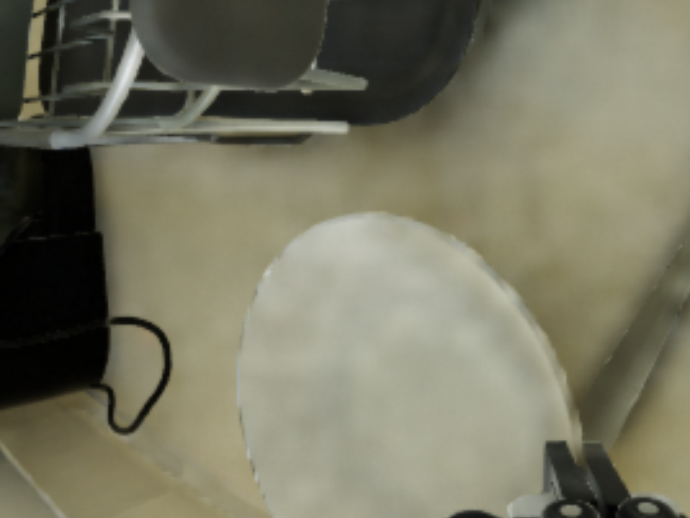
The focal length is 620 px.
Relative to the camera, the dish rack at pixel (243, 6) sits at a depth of thirteen centimetres.
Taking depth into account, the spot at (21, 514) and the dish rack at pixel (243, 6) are forty centimetres apart.
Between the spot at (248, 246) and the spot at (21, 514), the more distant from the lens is the spot at (21, 514).
